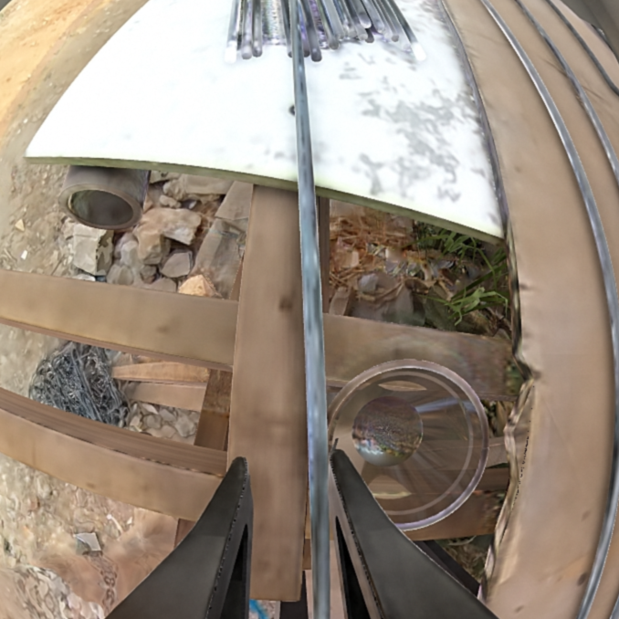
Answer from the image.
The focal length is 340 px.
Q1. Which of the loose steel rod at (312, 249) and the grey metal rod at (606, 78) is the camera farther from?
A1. The grey metal rod.

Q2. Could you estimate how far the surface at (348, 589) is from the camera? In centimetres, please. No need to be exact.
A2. About 7 cm.

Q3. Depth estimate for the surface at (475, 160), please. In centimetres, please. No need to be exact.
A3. About 17 cm.

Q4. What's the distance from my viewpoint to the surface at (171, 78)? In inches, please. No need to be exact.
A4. About 6 in.

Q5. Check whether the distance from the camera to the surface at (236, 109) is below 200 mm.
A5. Yes.

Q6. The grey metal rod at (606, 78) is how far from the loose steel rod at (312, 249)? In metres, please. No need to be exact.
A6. About 0.38 m.

